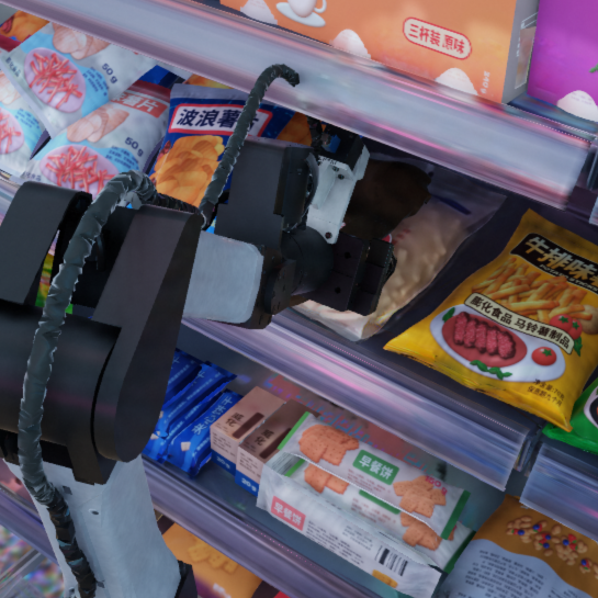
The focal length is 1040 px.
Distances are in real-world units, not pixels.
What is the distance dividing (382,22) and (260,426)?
1.968ft

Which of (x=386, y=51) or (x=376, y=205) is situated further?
(x=376, y=205)

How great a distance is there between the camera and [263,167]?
0.76 m

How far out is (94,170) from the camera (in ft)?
3.61

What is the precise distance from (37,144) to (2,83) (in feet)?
0.32

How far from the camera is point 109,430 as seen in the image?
0.47 meters

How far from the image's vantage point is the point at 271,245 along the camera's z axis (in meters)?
0.76

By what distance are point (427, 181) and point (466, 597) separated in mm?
434

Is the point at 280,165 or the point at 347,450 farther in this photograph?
the point at 347,450

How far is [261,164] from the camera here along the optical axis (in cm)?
75.6

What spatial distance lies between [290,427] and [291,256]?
472 mm

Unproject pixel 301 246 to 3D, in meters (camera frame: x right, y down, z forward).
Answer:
(0.002, -0.042, 0.827)

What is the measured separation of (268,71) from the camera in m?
0.76

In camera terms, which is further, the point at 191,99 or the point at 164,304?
the point at 191,99

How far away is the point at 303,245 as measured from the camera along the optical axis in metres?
0.83

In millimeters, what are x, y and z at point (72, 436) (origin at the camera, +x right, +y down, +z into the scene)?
(-104, 63, 480)

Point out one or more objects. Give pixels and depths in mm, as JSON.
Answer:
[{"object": "white breakfast biscuit pack", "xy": [314, 514], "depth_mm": 1145}]

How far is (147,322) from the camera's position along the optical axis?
0.48 meters
